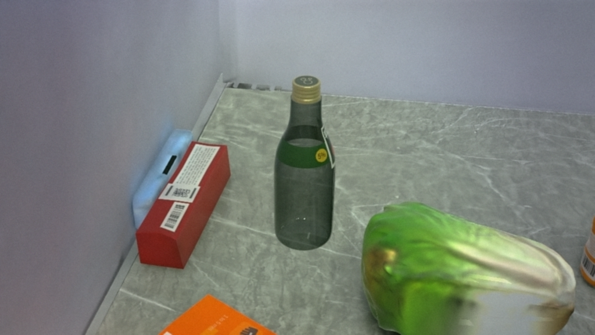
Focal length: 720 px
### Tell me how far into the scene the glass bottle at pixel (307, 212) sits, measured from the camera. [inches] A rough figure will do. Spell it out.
Thirty inches

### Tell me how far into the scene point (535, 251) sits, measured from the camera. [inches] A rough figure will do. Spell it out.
Twenty-five inches

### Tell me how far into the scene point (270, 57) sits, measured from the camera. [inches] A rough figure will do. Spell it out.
Forty-six inches

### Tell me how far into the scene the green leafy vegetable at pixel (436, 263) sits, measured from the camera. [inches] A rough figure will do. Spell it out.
Twenty-four inches

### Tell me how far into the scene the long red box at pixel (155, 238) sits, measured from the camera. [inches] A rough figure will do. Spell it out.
Twenty-nine inches

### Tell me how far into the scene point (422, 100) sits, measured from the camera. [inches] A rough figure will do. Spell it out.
Forty-four inches

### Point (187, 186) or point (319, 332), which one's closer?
Point (319, 332)

